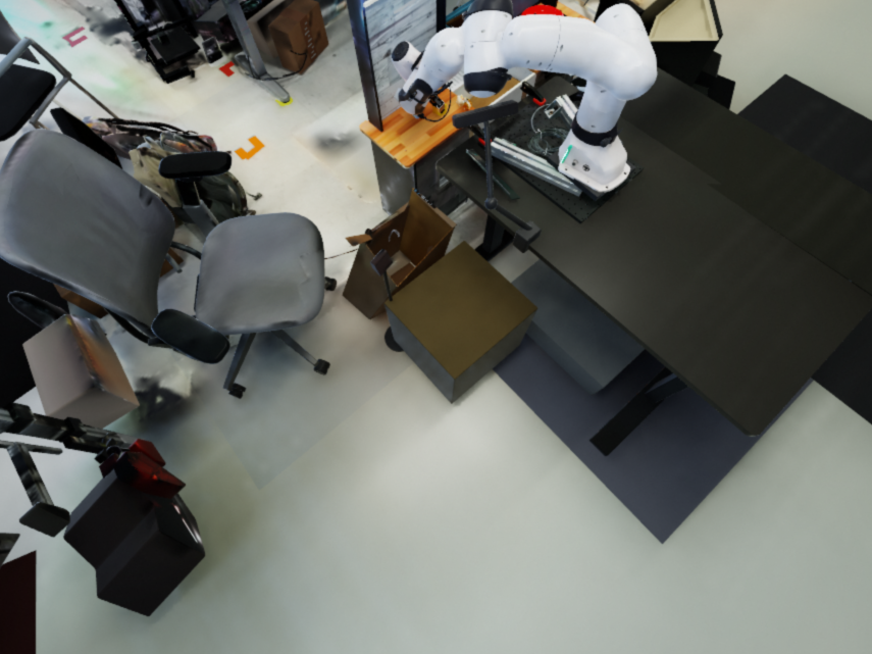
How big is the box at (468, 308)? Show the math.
Physical span: about 51.9 cm
Edge pixels: (411, 359), (505, 277)
Span in the image = sqrt((505 - 411)^2 + (359 - 277)^2) = 125 px
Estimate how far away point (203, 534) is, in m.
1.74
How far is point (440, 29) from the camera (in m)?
1.57
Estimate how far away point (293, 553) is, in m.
1.69
